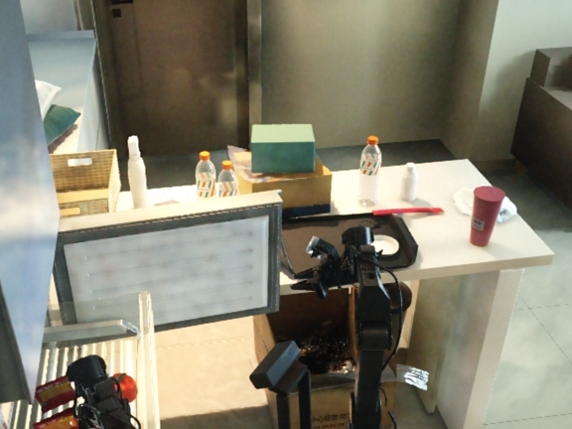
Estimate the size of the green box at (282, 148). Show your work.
True size ≈ 20.3 cm
Opposite edges: (251, 148), (314, 148)
Apparent size = 314 − 251 = 63 px
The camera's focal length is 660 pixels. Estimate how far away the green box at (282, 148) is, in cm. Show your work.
Depth = focal length × true size / apparent size = 660 × 20.3 / 63 = 212.7 cm
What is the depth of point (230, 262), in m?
1.715
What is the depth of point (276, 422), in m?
2.436
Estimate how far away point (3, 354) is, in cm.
105.4
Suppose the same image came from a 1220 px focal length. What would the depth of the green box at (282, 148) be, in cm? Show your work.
Depth = focal length × true size / apparent size = 1220 × 20.3 / 63 = 393.1 cm
